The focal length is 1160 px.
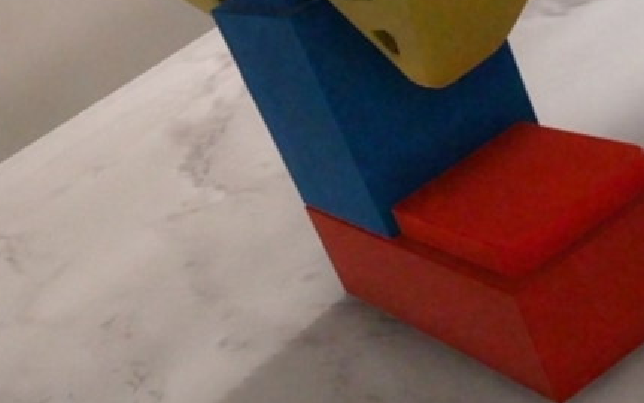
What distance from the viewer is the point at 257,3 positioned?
0.181 m

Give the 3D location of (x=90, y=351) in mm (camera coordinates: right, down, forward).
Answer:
(-49, 32, 240)

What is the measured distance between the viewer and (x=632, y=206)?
0.523 ft

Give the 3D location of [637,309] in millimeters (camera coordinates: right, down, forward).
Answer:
(44, 15, 162)

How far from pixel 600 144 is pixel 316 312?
0.219 feet

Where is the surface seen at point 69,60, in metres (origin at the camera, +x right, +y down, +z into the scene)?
(-0.106, -0.059, 0.485)

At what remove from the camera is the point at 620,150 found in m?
0.164

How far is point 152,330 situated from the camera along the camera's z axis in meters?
0.236

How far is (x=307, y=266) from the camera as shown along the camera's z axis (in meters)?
0.232

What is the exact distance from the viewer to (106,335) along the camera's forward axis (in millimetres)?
244

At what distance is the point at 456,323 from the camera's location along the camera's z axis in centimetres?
17.5

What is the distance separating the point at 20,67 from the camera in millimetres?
475

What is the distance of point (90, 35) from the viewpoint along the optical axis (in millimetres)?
488
